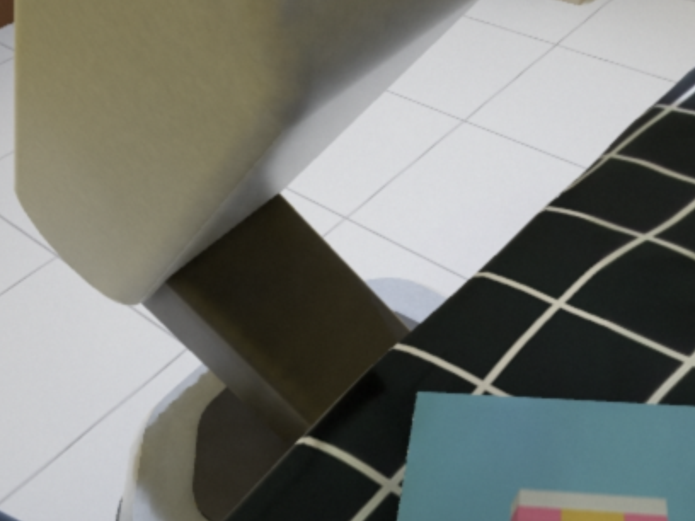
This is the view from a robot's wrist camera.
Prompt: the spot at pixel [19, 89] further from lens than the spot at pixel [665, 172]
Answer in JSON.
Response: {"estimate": true}

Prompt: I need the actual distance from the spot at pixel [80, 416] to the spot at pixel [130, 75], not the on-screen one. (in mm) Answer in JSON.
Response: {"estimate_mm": 957}

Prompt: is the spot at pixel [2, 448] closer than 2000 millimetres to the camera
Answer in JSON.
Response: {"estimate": true}

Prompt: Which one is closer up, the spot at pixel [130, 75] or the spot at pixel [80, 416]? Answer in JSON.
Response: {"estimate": "spot at pixel [130, 75]"}

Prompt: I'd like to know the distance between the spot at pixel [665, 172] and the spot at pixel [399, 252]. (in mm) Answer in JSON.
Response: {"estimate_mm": 1064}

